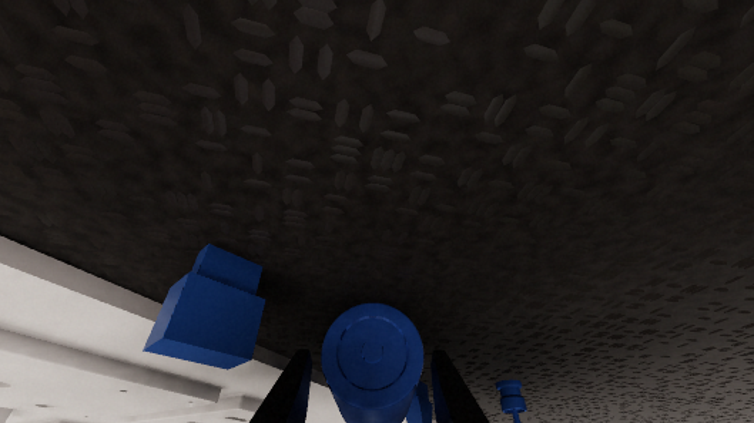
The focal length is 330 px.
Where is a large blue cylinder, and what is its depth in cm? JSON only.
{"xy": [372, 395], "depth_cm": 9.8}
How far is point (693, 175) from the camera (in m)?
0.071
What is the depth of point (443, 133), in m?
0.063
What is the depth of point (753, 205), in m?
0.077
